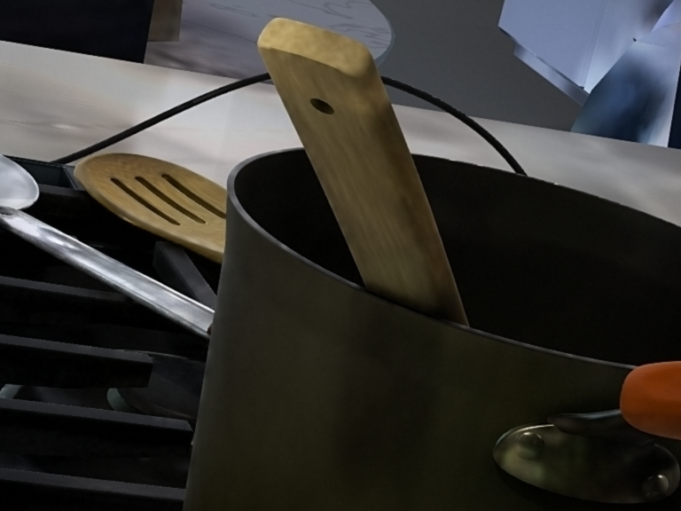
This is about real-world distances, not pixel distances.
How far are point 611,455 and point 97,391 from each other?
355 millimetres

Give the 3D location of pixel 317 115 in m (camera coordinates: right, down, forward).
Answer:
(-0.005, -0.031, 0.581)

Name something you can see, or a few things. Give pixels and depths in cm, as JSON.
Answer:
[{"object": "wooden utensil", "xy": [340, 107], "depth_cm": 57.1}, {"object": "thin black cable", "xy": [228, 87], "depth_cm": 124.3}]

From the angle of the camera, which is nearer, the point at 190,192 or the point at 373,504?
the point at 373,504

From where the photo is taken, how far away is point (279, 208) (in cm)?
76.3

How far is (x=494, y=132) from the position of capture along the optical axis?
1.502 m

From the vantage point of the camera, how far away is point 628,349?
0.797m

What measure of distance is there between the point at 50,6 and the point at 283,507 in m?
0.979

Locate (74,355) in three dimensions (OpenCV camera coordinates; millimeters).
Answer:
(-89, 33, 884)

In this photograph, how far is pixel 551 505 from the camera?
2.168 feet

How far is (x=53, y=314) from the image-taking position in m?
0.943

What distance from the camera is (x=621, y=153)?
153.0 cm

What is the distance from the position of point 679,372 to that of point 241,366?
0.149 m

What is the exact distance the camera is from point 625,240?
79.7 cm

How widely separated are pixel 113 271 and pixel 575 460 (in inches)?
13.52

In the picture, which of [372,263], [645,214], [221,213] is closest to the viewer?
[372,263]

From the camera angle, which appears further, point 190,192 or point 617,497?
point 190,192

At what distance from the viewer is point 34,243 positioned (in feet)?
3.216
